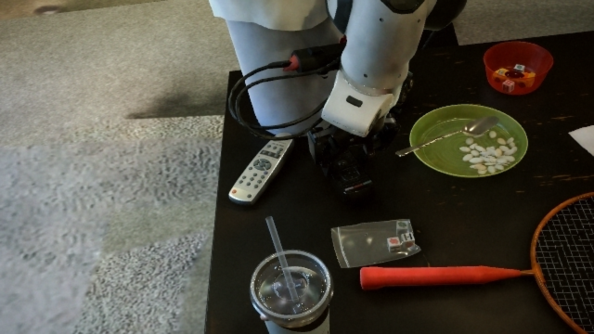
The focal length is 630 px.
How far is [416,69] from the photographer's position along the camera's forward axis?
122.0 cm

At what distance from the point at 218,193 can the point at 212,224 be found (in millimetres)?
519

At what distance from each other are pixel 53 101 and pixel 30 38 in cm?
50.5

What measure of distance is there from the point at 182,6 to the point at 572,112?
1.730 metres

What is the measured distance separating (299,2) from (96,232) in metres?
0.901

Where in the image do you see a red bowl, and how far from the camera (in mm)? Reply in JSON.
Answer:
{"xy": [500, 58], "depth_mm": 1178}

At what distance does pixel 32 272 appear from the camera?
4.772 ft

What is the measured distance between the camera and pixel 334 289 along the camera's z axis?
843 millimetres

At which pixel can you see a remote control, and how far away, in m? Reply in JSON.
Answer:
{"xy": [263, 171], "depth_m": 1.010}

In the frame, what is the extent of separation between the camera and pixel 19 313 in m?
1.367

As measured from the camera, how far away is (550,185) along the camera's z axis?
946 millimetres

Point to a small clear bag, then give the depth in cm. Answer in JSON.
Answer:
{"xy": [398, 241], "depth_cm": 86.9}

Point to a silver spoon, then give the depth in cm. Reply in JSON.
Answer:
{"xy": [484, 126], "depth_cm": 105.2}

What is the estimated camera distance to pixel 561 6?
2131 millimetres

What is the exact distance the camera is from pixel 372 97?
0.791 m

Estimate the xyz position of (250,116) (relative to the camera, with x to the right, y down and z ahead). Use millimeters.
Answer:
(-87, -94, 1161)

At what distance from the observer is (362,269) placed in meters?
0.825

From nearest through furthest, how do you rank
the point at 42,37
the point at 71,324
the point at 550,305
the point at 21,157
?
the point at 550,305 < the point at 71,324 < the point at 21,157 < the point at 42,37

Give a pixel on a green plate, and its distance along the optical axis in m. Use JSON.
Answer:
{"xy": [438, 156], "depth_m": 1.019}

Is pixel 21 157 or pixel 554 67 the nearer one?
pixel 554 67

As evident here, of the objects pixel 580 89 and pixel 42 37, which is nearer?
pixel 580 89

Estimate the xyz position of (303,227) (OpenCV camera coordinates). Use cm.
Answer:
(1.0, 9.1, 93.4)
